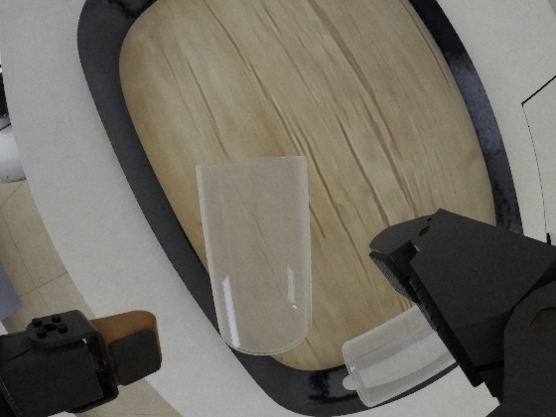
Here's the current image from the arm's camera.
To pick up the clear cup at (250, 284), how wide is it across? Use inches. From the image, the width of the clear cup at (250, 284) is estimated at 2.3 inches.
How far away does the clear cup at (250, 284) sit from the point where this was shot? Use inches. The clear cup at (250, 284) sits 5.2 inches from the camera.
